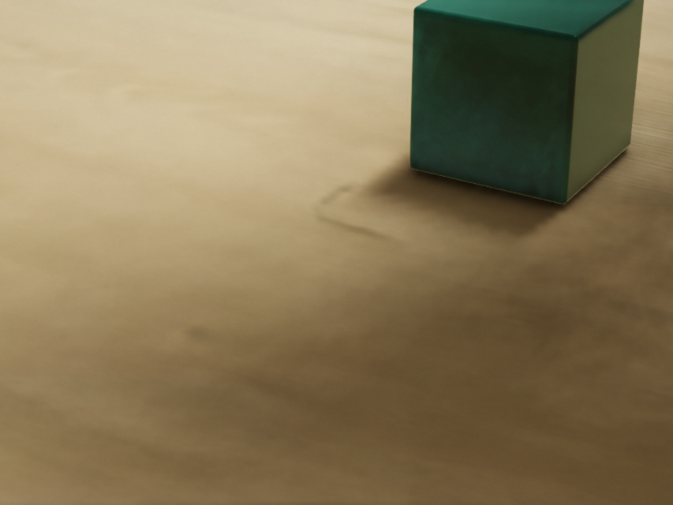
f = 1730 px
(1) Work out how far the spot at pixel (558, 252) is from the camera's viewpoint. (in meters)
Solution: 0.462
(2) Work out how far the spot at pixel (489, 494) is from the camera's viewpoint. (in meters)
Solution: 0.360
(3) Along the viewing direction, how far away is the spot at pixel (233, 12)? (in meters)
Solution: 0.640
